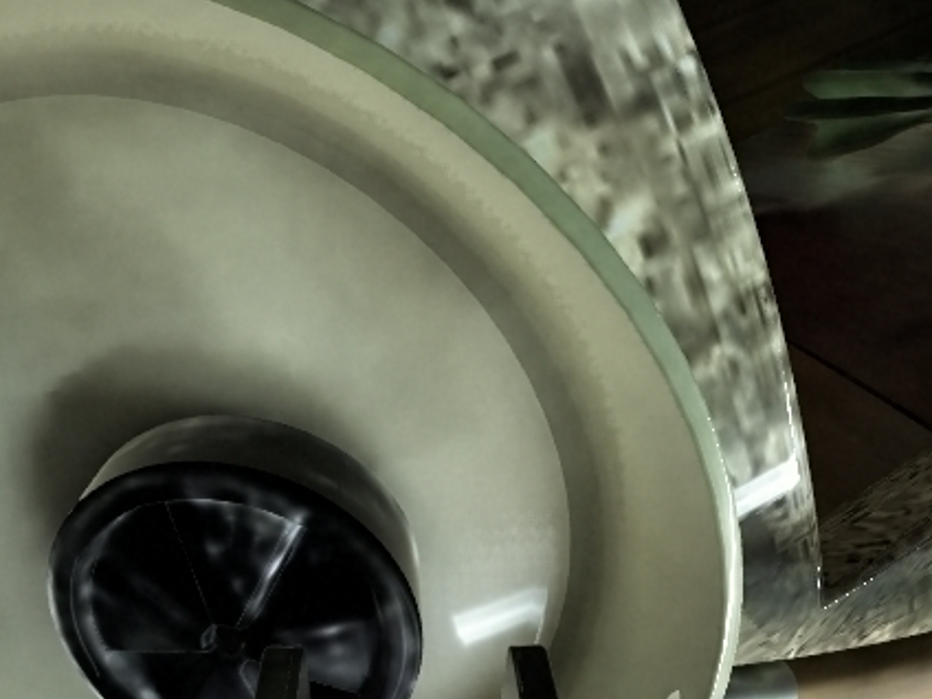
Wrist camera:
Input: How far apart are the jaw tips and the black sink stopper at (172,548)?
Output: 59 millimeters
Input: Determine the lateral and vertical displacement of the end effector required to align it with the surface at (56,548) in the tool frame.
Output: left 78 millimeters and up 12 millimeters
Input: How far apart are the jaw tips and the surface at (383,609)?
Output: 17 millimeters
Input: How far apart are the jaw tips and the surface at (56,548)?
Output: 81 millimeters
